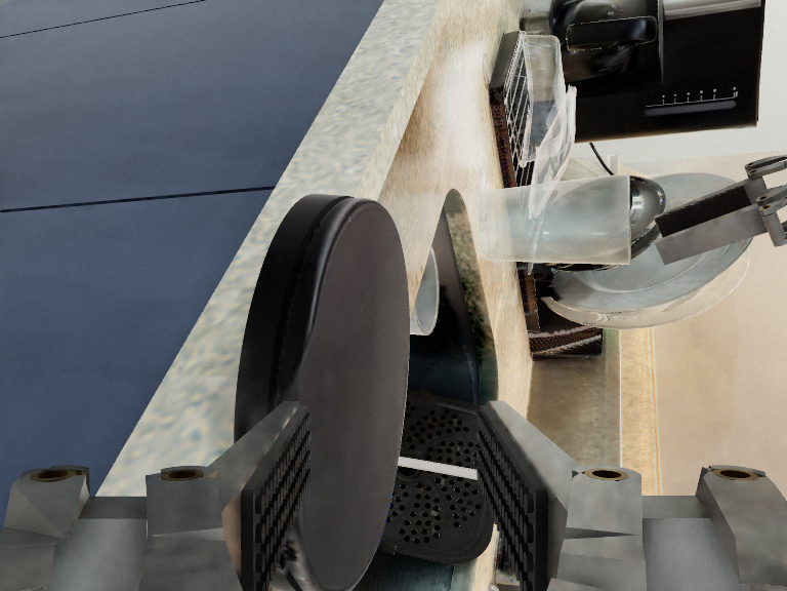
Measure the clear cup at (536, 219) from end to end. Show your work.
Physical size ≈ 13.7 cm
Edges: (476, 219), (630, 219)
Apparent size = 630 - 476 = 154 px
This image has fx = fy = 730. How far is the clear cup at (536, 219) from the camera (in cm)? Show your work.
Depth = focal length * physical size / apparent size = 730 * 13.7 / 154 = 64.9 cm
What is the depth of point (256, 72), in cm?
63.5
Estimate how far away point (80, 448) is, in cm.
32.8
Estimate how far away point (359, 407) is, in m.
0.30
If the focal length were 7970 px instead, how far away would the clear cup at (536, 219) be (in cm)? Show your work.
Depth = focal length * physical size / apparent size = 7970 * 13.7 / 154 = 709.0 cm
